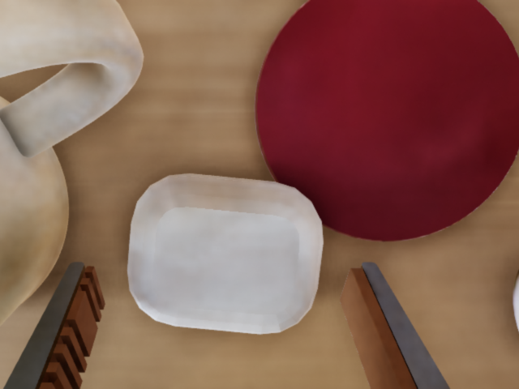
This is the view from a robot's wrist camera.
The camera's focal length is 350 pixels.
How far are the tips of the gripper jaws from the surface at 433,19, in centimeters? 10.2cm
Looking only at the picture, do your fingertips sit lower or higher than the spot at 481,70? lower
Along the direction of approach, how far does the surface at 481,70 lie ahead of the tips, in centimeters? 4.6cm
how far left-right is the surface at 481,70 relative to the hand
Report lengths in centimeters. right: 8.0cm
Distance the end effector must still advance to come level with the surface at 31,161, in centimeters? 1.0cm
